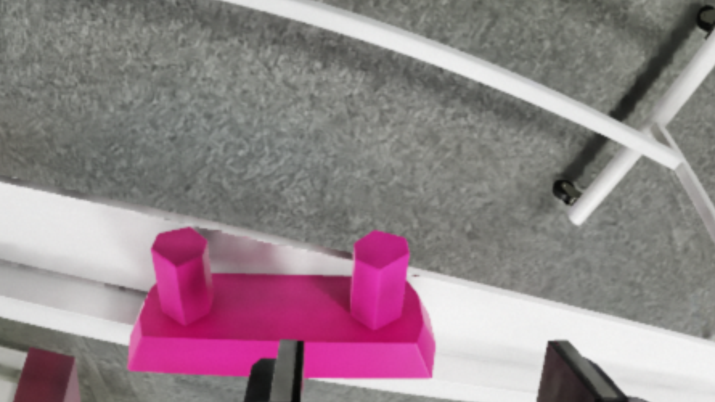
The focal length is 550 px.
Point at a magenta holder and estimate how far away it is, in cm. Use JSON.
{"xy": [351, 309], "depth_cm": 26.4}
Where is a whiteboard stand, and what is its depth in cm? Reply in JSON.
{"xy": [508, 335], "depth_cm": 34.0}
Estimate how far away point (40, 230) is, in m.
0.26
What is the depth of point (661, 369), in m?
0.39
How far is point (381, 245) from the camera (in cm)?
25.0
